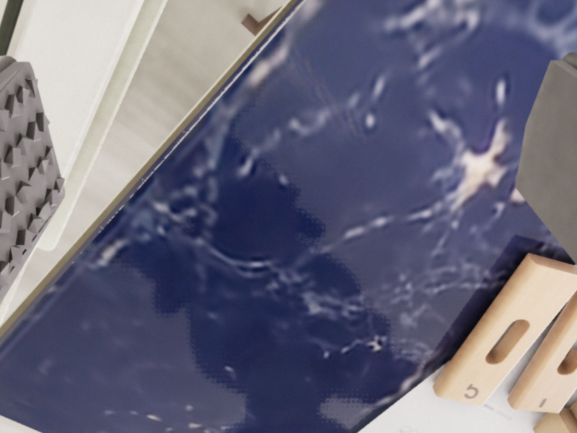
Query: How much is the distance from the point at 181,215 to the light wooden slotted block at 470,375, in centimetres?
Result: Approximately 16 centimetres.
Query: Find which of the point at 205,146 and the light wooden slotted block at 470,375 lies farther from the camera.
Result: The light wooden slotted block at 470,375.
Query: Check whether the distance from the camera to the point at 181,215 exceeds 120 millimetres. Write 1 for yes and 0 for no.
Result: 1
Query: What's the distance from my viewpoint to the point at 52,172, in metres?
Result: Approximately 0.09 metres.
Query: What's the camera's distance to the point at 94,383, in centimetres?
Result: Approximately 27 centimetres.
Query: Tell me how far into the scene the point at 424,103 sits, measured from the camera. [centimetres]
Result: Approximately 19 centimetres.
